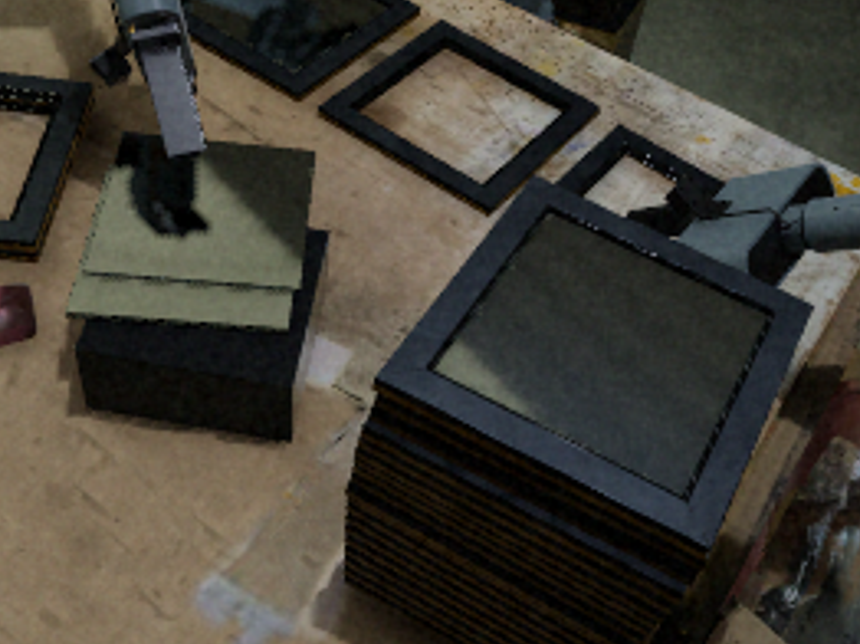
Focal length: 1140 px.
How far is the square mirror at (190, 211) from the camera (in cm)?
89.1
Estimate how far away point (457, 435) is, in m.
0.646
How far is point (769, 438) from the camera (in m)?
0.994
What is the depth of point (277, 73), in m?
1.146
